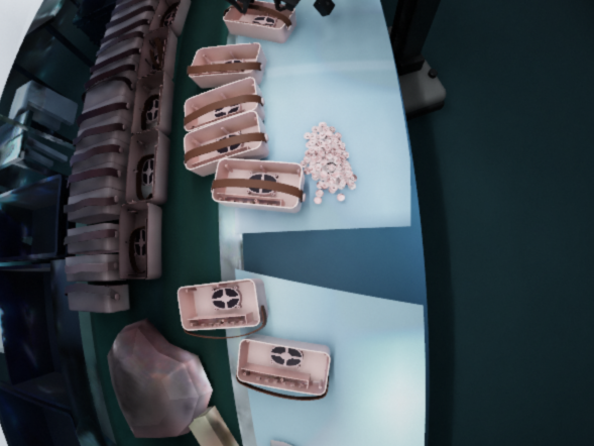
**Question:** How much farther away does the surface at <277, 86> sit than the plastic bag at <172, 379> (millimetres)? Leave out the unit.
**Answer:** 129

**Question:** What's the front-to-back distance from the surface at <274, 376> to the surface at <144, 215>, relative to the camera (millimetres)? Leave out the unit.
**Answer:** 132

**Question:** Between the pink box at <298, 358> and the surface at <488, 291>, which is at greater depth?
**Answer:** surface at <488, 291>

